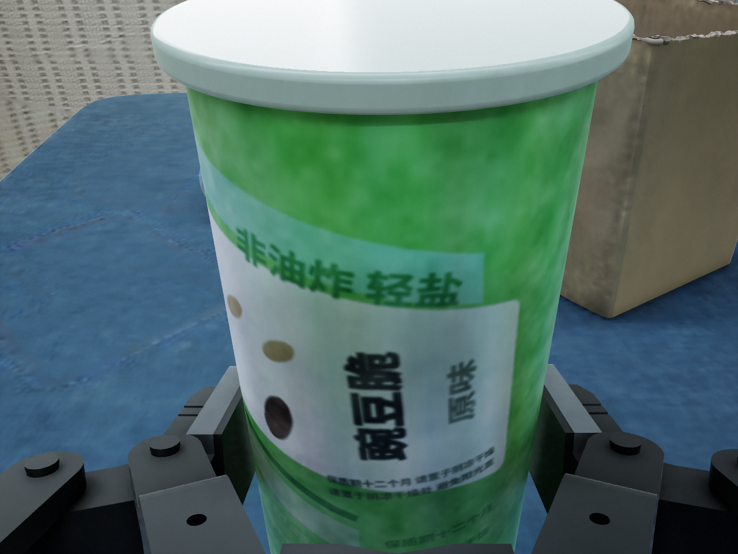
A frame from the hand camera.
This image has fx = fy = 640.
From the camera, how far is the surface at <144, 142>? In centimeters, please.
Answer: Roughly 65.4 cm from the viewpoint.
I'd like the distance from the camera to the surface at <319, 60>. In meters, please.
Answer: Depth: 0.073 m.
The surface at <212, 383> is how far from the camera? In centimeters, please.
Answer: It's about 33.2 cm away.
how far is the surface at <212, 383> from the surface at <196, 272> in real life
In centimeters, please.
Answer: 11.8 cm or so.
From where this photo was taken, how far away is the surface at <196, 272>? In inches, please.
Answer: 16.9 in or so.
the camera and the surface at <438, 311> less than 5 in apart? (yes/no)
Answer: yes
